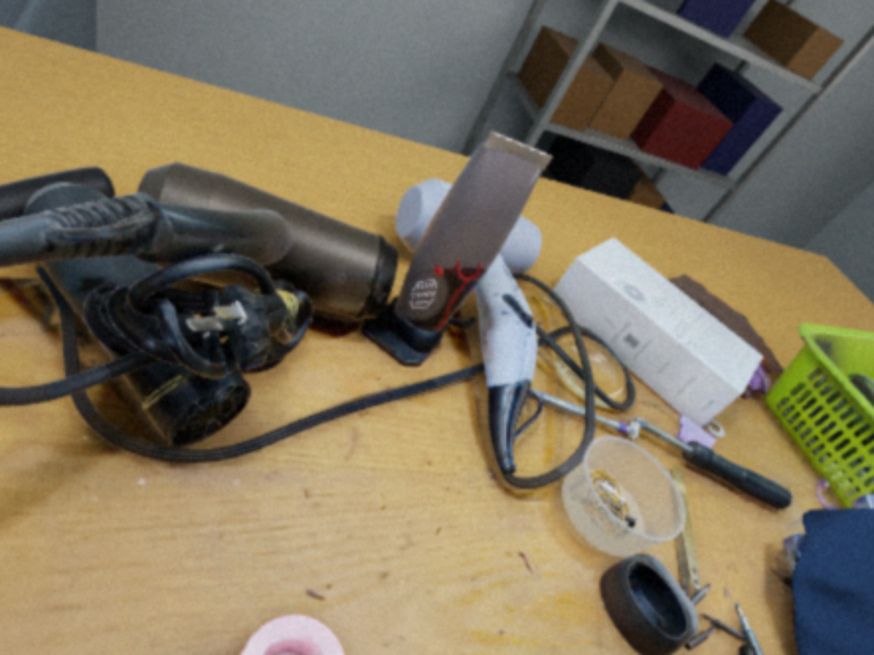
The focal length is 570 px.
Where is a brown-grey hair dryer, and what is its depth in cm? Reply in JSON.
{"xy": [178, 214], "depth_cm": 21.1}
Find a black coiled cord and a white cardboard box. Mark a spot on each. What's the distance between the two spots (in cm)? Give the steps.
Black coiled cord: at (250, 341), depth ≈ 22.4 cm
White cardboard box: at (718, 363), depth ≈ 44.7 cm
Difference across the image ≈ 30.3 cm
Depth difference = 44.7 − 22.4 = 22.3 cm
Distance = √(difference across the image² + depth difference²) = √(30.3² + 22.3²) = 37.6 cm
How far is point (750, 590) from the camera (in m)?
0.365
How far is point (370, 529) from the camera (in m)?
0.290
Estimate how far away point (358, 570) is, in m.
0.274
